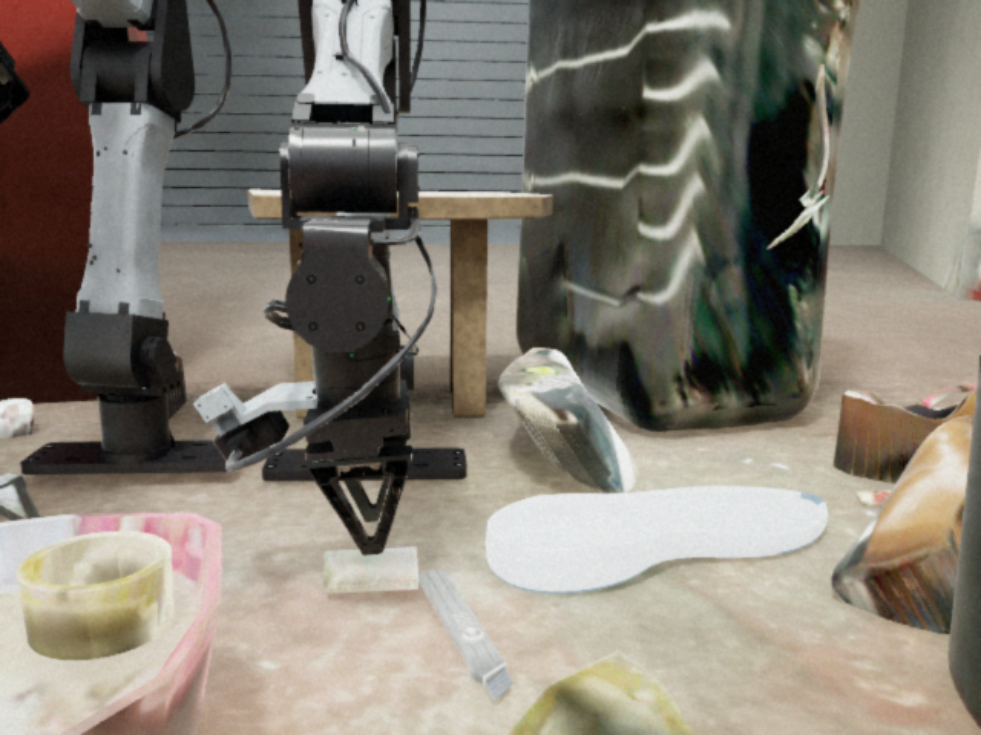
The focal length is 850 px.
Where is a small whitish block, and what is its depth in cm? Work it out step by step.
Pixel: (360, 567)
Opposite edges: (323, 572), (416, 568)
Span in the image = sqrt((416 - 323)**2 + (572 - 568)**2) = 93 px
True span ~ 6.5 cm
Distance = focal length * true span / span in the image = 850 * 6.5 / 93 = 59.4 cm
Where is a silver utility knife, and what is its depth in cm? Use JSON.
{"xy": [457, 623], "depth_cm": 55.5}
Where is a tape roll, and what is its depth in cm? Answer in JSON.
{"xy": [88, 617], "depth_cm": 38.8}
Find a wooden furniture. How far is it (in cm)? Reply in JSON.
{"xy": [463, 245], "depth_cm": 100.4}
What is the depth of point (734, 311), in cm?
95.1
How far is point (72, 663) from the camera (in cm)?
39.1
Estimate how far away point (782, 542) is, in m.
0.68
